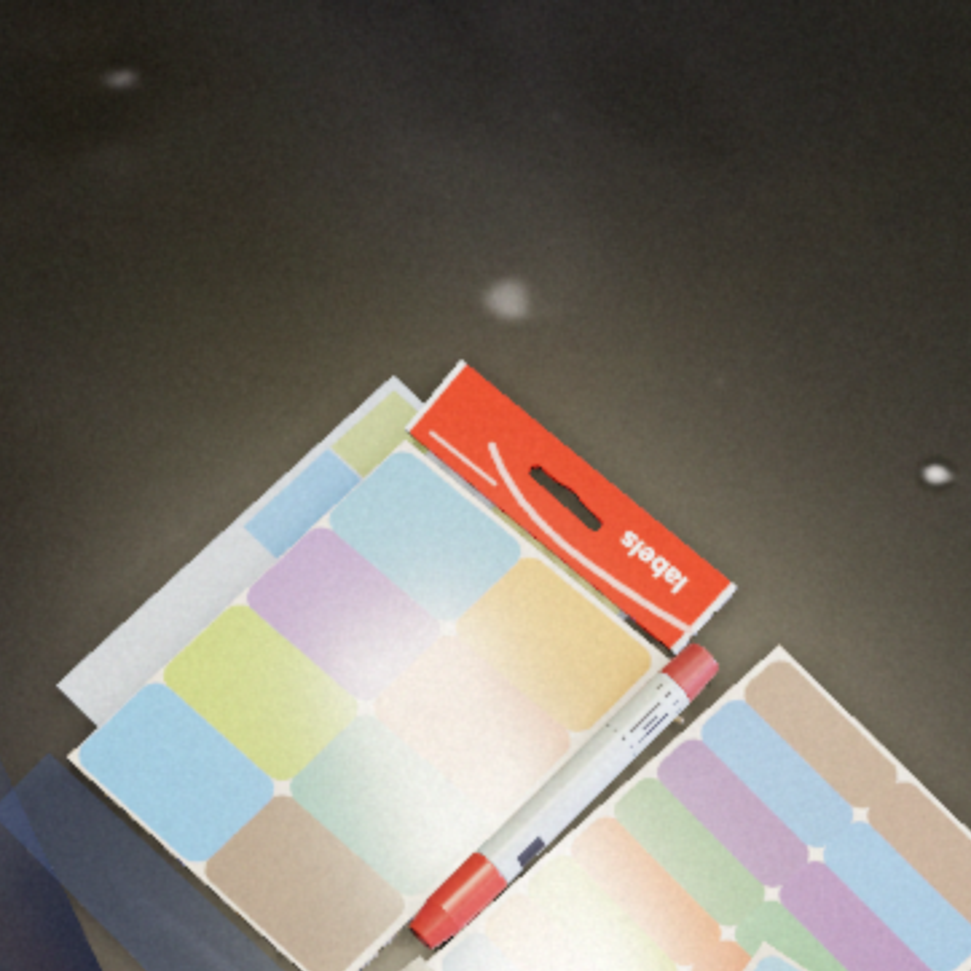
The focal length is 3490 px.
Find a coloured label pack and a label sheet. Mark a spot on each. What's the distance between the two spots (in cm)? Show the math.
Coloured label pack: at (460, 709), depth ≈ 127.1 cm
Label sheet: at (234, 567), depth ≈ 129.8 cm
Difference in the image plane ≈ 9.9 cm
Depth difference = 129.8 − 127.1 = 2.7 cm
Total distance = √(difference in the image plane² + depth difference²) = √(9.9² + 2.7²) = 10.3 cm
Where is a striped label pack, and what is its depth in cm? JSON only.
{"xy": [688, 843], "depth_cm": 125.3}
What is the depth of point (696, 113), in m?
1.356
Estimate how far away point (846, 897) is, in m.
1.244
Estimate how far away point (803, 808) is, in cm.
125.6
